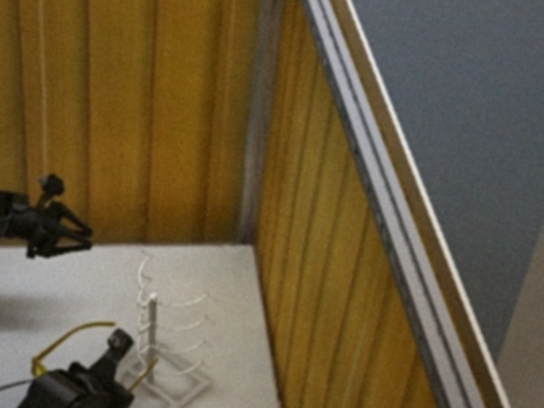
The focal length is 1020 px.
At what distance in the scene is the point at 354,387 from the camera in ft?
4.285

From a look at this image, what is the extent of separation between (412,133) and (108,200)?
0.634m

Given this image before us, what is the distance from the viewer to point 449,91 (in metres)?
2.047

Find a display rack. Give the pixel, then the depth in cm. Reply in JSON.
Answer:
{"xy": [181, 402], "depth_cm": 176.4}

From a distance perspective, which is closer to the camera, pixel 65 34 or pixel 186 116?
pixel 65 34

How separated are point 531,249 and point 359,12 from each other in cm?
78.8

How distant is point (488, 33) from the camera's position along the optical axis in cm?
197.0

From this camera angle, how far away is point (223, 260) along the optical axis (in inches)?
80.92

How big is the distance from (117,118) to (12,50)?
235 millimetres

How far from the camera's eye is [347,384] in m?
1.336

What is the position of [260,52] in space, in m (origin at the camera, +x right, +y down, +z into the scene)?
(-0.021, -0.275, 1.842)

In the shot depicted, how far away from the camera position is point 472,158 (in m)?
2.169

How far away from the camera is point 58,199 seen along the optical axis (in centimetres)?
204.0

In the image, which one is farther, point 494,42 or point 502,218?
point 502,218

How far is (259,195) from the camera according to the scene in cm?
205.6

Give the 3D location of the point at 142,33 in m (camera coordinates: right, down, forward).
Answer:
(-0.232, -0.307, 1.823)

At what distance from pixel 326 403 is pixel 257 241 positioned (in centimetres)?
66.9

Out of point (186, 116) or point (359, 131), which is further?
point (186, 116)
